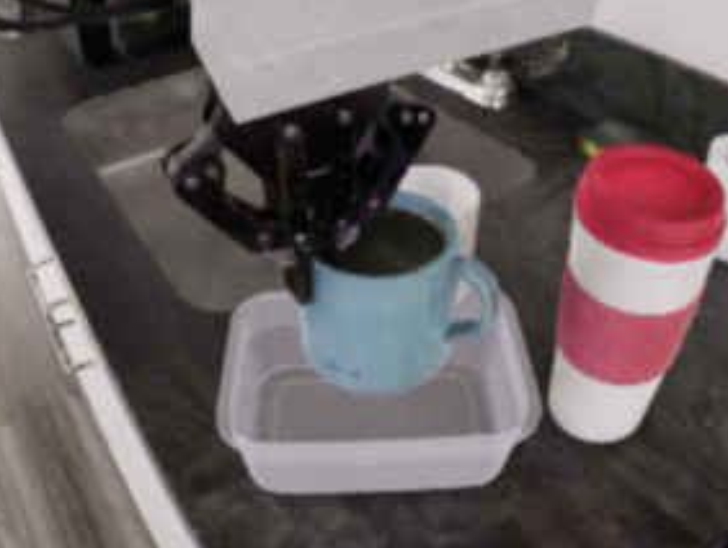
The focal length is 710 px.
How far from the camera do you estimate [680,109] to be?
2.280ft

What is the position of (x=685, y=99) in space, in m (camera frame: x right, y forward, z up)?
(0.342, 0.684, 0.169)

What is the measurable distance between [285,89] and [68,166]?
0.642 metres

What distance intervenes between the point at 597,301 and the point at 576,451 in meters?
0.121

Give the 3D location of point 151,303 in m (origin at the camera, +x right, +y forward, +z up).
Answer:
(-0.173, 0.566, -0.026)

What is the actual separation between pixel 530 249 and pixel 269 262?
13.30 inches

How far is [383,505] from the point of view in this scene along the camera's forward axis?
0.422m

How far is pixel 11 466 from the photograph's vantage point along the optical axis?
1.414 meters

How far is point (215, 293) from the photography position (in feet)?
2.579

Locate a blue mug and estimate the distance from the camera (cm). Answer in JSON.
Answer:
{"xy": [378, 329], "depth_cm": 35.0}

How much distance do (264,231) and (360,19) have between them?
0.478 feet

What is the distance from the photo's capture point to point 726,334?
524mm

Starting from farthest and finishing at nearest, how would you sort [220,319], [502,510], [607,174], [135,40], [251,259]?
[135,40], [251,259], [220,319], [502,510], [607,174]

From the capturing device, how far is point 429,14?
190 mm

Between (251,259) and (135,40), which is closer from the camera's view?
(251,259)

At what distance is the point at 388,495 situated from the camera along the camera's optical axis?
42.8 centimetres

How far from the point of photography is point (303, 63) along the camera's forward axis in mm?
181
